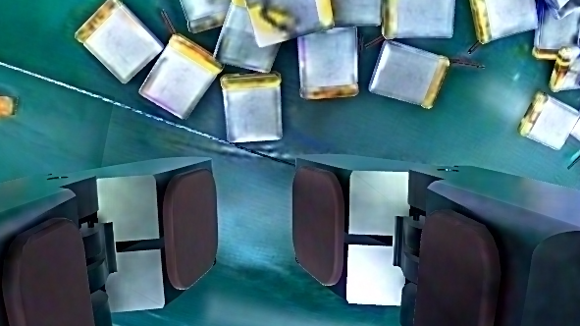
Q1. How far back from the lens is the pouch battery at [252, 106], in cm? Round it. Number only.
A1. 15

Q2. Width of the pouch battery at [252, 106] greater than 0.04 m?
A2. Nope.

